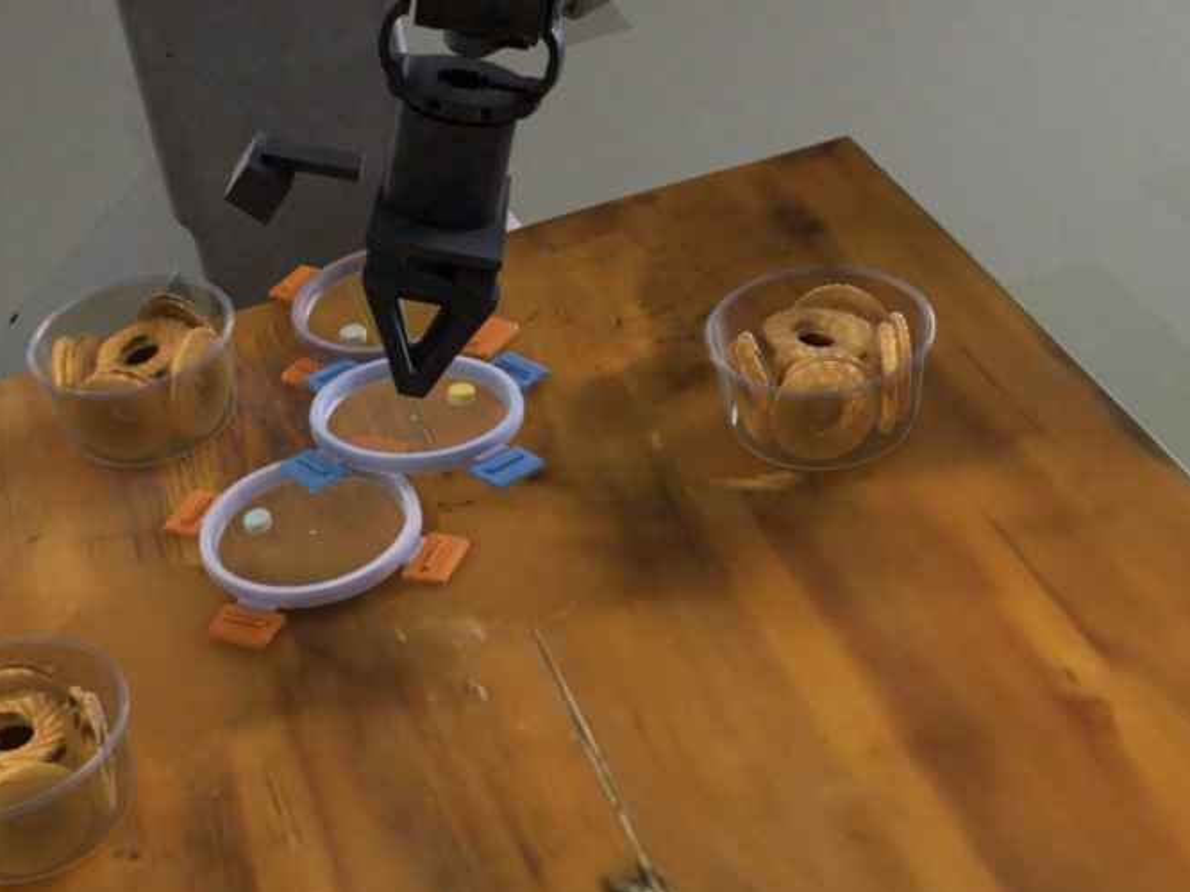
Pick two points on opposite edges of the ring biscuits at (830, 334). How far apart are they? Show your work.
Actual size: about 6.2 cm
Endpoints: (757, 340), (873, 332)
Apparent size = sqrt((873 - 757)^2 + (340 - 332)^2) = 116 px
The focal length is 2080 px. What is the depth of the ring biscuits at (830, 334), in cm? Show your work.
Distance from the camera = focal length * actual size / apparent size = 2080 * 6.2 / 116 = 111.2 cm
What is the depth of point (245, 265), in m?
1.476
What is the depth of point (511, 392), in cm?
115.8
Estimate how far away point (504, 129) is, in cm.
98.0
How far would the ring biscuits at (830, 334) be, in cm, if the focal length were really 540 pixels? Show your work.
Distance from the camera = focal length * actual size / apparent size = 540 * 6.2 / 116 = 28.9 cm
